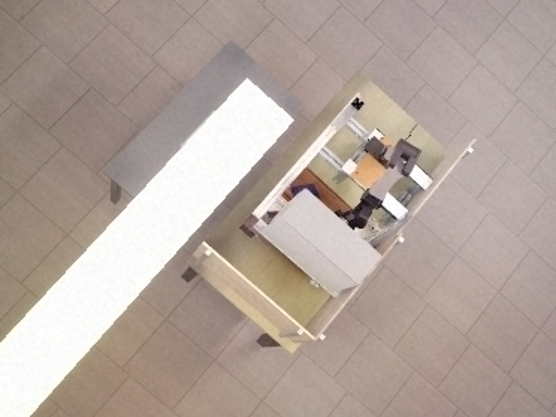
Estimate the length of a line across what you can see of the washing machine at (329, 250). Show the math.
Actual span ≈ 38.9 cm
Edges: (282, 208), (362, 280)
Span in the image = √((362 − 282)² + (280 − 208)²) = 108 px
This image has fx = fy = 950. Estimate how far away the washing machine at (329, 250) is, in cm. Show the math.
Distance from the camera = focal length × actual span / span in the image = 950 × 38.9 / 108 = 342.2 cm
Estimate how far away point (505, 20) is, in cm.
530.1
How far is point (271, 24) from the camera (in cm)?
492.3
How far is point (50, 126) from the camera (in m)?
4.540
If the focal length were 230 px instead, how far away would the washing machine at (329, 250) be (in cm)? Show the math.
Distance from the camera = focal length × actual span / span in the image = 230 × 38.9 / 108 = 82.8 cm
